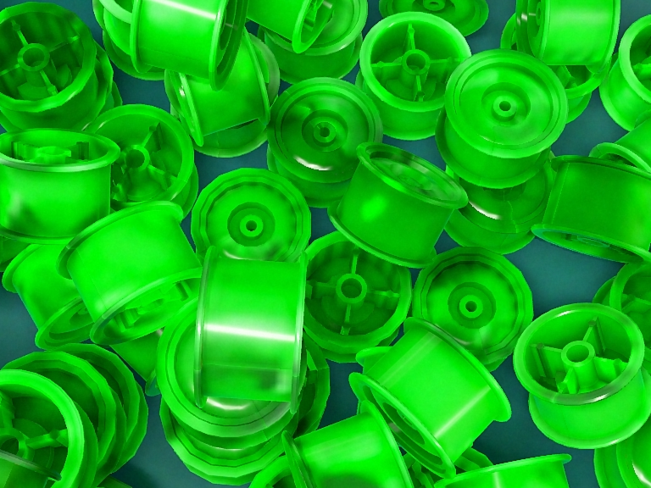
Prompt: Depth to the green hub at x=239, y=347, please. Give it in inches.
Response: 7.7

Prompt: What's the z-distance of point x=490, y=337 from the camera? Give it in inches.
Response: 10.8

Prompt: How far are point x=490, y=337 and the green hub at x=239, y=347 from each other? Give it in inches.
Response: 3.9

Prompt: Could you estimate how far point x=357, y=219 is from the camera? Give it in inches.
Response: 10.6

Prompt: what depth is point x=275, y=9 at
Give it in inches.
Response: 10.9

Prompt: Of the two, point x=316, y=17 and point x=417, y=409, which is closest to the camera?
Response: point x=417, y=409

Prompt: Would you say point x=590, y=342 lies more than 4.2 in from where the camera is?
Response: Yes.

